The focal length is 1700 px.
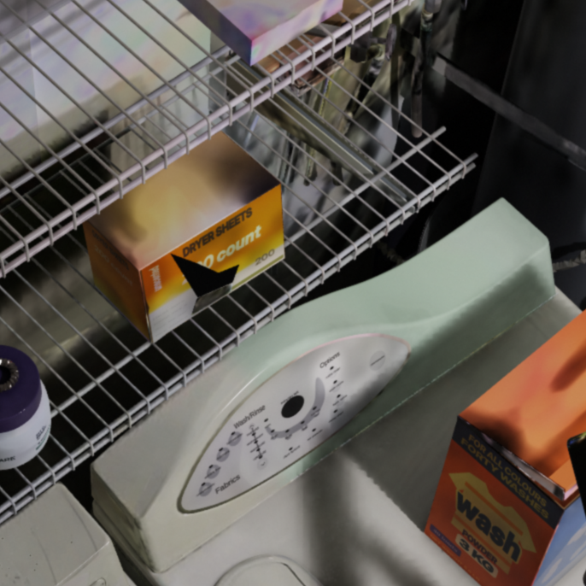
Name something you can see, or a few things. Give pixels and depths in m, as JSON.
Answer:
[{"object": "white jar", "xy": [27, 442], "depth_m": 1.676}]

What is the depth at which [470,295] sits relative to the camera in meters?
2.148

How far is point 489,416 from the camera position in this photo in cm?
180.8

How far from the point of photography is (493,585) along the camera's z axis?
197.5 cm

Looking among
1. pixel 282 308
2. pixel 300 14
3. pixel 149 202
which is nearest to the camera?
pixel 300 14

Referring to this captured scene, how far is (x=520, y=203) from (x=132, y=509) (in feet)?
2.651

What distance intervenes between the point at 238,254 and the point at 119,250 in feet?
0.464

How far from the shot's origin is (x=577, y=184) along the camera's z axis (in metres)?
2.310

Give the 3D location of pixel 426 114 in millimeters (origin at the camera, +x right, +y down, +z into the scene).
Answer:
(209, -280, 2667)

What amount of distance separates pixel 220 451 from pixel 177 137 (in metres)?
0.590

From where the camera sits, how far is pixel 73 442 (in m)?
2.506

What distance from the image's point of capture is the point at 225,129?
7.296 ft

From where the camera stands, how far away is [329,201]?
102.82 inches

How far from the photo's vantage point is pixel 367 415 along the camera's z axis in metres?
2.103

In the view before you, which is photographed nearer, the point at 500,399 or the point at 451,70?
the point at 500,399

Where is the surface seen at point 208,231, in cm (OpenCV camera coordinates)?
(-8.6, -6.3, 171.9)

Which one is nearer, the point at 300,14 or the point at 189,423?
the point at 300,14

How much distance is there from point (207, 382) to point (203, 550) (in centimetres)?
20.4
